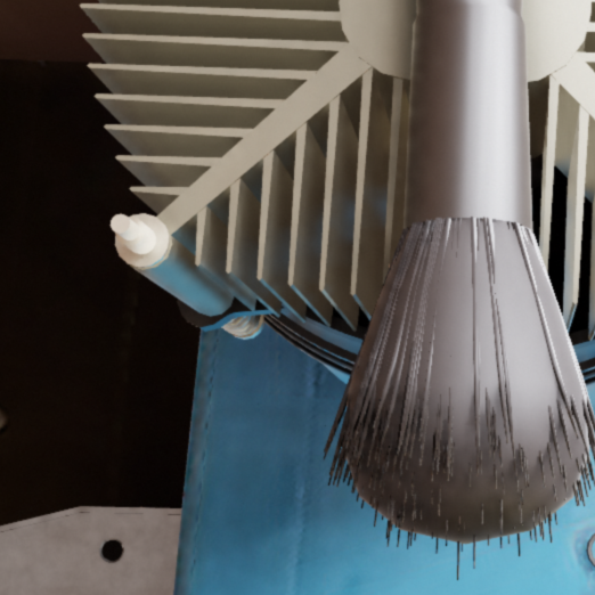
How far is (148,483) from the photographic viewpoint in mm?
1024

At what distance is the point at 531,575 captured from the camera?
0.30m

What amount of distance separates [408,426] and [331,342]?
7.9 cm

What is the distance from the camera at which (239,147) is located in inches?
6.68

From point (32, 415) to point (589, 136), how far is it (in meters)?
0.91

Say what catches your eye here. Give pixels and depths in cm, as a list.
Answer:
- brush [496,424]: 13.8 cm

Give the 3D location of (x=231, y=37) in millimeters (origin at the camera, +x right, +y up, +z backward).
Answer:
(-8, 33, -181)

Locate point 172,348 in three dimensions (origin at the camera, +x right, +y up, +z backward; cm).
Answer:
(-8.9, -3.7, -103.7)

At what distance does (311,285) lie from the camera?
0.593 feet

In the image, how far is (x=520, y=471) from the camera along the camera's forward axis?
5.47 inches

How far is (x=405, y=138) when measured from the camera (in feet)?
0.58

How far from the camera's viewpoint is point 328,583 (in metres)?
0.30

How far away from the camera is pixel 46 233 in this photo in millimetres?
1064
